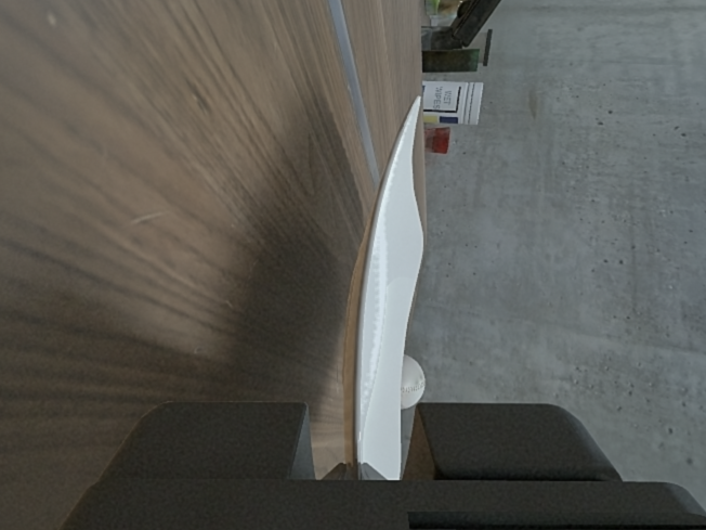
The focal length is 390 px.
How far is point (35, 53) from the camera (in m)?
0.088
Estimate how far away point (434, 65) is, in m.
0.649
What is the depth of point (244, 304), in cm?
19.1
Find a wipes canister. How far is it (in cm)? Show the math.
Position in the image: (452, 95)
Edges: (451, 123), (452, 82)
Apparent size = √((452 - 451)² + (123 - 82)²) = 41 px
Real size ≈ 10.1 cm
Depth = focal length × real size / apparent size = 390 × 10.1 / 41 = 96.1 cm
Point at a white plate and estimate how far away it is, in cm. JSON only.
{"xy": [369, 349], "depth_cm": 23.6}
